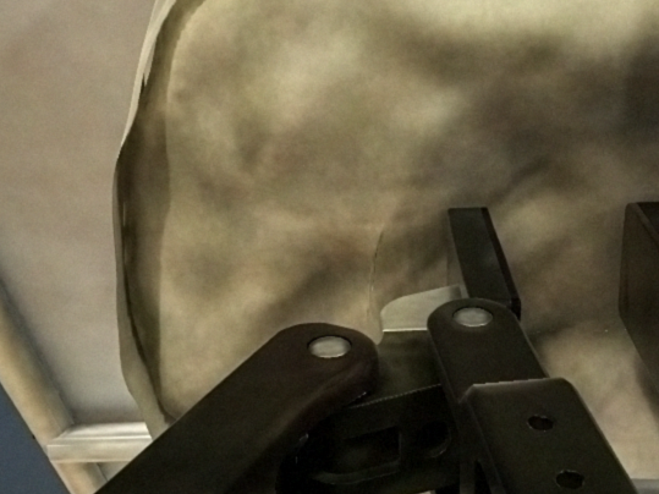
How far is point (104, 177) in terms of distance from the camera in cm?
34.2

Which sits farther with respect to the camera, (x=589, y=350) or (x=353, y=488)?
(x=589, y=350)

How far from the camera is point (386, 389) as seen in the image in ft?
0.40

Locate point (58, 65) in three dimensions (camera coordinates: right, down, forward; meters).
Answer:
(-0.081, -0.054, 0.303)

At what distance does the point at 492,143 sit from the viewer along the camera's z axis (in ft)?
0.52

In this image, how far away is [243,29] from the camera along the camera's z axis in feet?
0.51

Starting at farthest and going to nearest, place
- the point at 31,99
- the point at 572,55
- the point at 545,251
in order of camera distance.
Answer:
1. the point at 31,99
2. the point at 545,251
3. the point at 572,55

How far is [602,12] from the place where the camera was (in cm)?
14.0

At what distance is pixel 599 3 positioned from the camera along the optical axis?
0.14 metres

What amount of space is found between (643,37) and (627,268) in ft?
0.14

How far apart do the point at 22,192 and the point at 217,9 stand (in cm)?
21.4

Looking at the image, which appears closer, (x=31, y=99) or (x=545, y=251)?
(x=545, y=251)

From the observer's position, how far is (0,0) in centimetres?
28.5

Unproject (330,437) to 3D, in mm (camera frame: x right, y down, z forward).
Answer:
(0, 23, 119)

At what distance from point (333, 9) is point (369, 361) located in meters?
0.06

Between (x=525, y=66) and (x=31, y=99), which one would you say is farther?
(x=31, y=99)

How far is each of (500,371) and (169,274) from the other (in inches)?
3.34

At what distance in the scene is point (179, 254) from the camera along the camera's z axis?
17.9 cm

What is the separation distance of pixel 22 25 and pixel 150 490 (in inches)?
8.82

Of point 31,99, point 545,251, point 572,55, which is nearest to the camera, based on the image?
point 572,55

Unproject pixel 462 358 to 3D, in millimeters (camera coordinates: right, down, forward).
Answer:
(16, 13, 116)

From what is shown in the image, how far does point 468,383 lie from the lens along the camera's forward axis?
0.11 m
